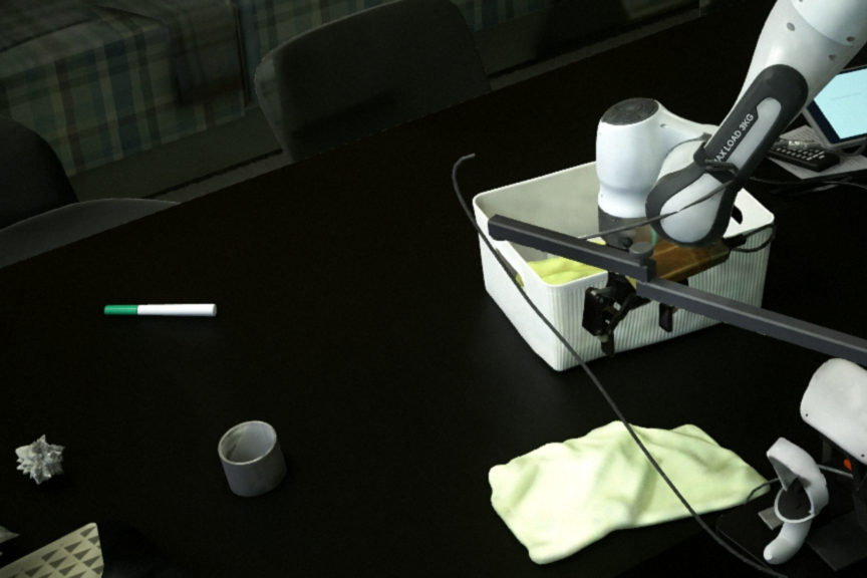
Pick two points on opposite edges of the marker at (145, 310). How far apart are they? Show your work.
Physical span ~ 18.4 cm
Edges: (104, 310), (216, 310)
Span in pixels = 216 - 104 = 112 px
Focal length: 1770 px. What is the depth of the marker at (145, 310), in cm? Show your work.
Depth = focal length * physical span / span in pixels = 1770 * 18.4 / 112 = 290.8 cm
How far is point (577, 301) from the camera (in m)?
2.550
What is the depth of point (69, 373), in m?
2.692
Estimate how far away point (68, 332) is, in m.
2.785
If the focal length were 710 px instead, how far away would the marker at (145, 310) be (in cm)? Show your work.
Depth = focal length * physical span / span in pixels = 710 * 18.4 / 112 = 116.6 cm
